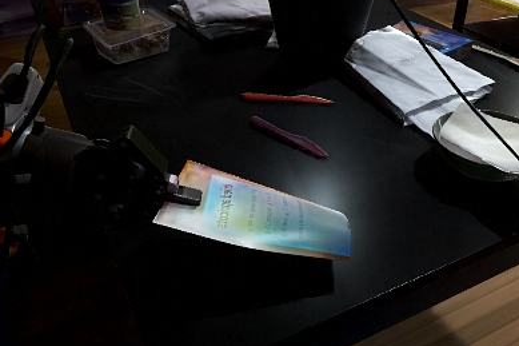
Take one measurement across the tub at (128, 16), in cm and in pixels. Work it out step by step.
True span ≈ 5.2 cm
Edges: (118, 4), (121, 30)
Apparent span = √((121 - 118)² + (30 - 4)²) = 26 px
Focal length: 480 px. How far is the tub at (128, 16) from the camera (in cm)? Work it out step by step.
Depth = focal length × true span / apparent span = 480 × 5.2 / 26 = 96.0 cm
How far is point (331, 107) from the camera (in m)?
0.91
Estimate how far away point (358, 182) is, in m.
0.72
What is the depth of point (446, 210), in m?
0.67
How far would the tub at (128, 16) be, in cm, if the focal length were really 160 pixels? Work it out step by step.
Depth = focal length × true span / apparent span = 160 × 5.2 / 26 = 32.0 cm
